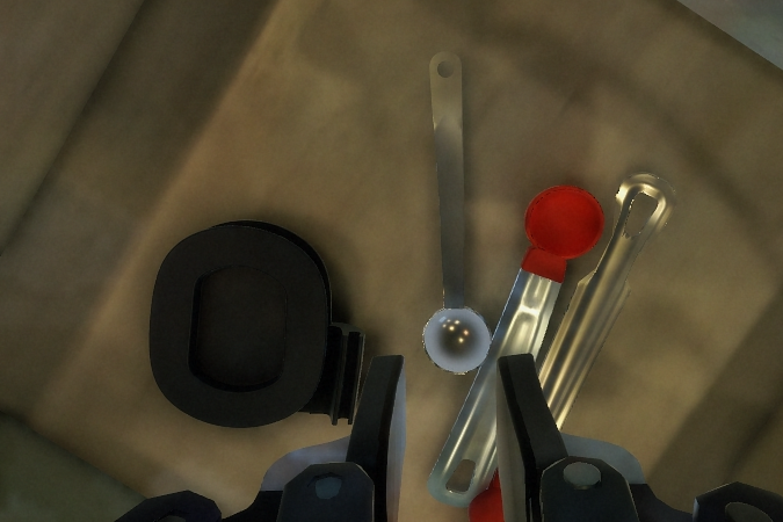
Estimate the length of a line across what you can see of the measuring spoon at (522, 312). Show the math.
Actual size ≈ 11.3 cm
Edge pixels: (438, 500), (579, 188)
Apparent size = √((579 − 438)² + (500 − 188)²) = 342 px
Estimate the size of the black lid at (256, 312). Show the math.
Actual size ≈ 6.4 cm
Edge pixels: (256, 220), (256, 426)
Apparent size = 426 − 220 = 206 px
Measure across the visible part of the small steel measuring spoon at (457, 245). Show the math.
Actual size ≈ 10.1 cm
Edge pixels: (457, 55), (457, 374)
Apparent size = 374 − 55 = 319 px
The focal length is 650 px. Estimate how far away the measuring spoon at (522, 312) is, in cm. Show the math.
Distance from the camera = focal length × actual size ÷ apparent size = 650 × 11.3 ÷ 342 = 21.5 cm
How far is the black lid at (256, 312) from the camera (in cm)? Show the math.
Distance from the camera = focal length × actual size ÷ apparent size = 650 × 6.4 ÷ 206 = 20.2 cm
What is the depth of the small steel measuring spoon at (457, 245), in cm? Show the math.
Distance from the camera = focal length × actual size ÷ apparent size = 650 × 10.1 ÷ 319 = 20.6 cm
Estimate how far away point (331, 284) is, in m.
0.212
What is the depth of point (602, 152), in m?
0.206
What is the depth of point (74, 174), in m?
0.210
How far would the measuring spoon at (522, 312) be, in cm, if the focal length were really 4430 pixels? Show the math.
Distance from the camera = focal length × actual size ÷ apparent size = 4430 × 11.3 ÷ 342 = 146.4 cm
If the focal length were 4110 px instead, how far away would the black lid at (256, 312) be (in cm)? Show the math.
Distance from the camera = focal length × actual size ÷ apparent size = 4110 × 6.4 ÷ 206 = 127.7 cm
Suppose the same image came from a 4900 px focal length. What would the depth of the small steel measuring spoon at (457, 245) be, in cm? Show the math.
Distance from the camera = focal length × actual size ÷ apparent size = 4900 × 10.1 ÷ 319 = 155.1 cm
